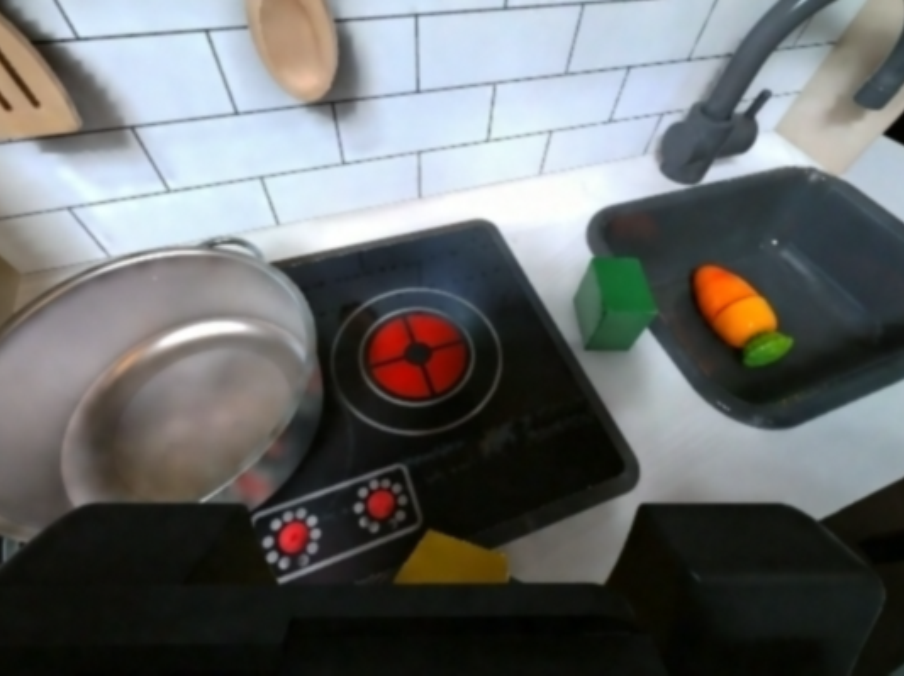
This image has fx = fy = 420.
| Cam view up-or-down from the gripper axis for the tap spout at (772, 34) | up |
| lateral correction for the tap spout at (772, 34) | right |
| offset from gripper axis to the green block at (621, 300) (centimetres) | right 9.1; up 7.5 |
| fingertips to the tap lever (centimetres) | 36.8 |
| fingertips → the wooden spoon (centimetres) | 23.0 |
| the silver pot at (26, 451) forward distance from tips along the gripper's axis (centimetres) | 3.4 |
